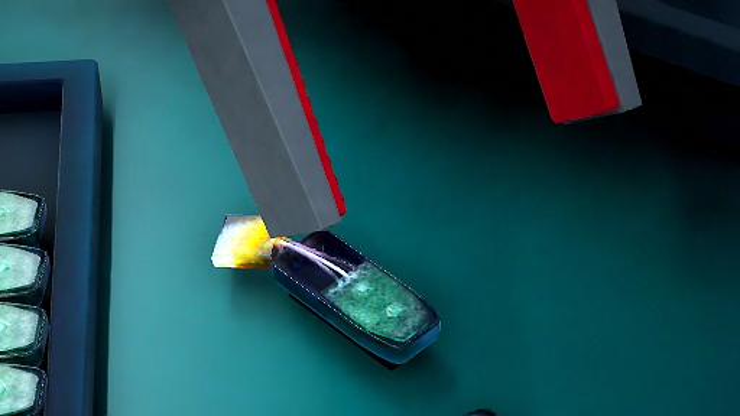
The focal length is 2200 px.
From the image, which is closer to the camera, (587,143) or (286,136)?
(286,136)

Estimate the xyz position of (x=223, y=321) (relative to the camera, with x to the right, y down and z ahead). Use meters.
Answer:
(-0.038, 0.029, 0.566)

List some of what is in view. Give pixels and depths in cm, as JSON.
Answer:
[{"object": "circuit board", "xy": [360, 291], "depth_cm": 55.3}]

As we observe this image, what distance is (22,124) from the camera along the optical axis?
0.616m

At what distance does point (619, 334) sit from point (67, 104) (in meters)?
0.165

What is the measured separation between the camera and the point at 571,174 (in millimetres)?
605

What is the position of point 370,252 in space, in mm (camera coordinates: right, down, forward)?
(0, 12, 584)

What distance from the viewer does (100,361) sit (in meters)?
0.557

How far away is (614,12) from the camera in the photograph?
44.5 cm

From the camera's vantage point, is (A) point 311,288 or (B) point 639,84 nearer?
(A) point 311,288

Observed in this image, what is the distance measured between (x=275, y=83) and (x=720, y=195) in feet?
0.726

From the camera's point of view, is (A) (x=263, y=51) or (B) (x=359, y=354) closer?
(A) (x=263, y=51)

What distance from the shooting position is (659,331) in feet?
1.840

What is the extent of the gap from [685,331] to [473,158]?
0.279 feet

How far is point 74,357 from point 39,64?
11.5 centimetres

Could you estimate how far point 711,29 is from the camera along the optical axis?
1.855ft

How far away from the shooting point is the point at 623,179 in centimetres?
60.3

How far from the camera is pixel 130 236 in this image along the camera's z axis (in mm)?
590
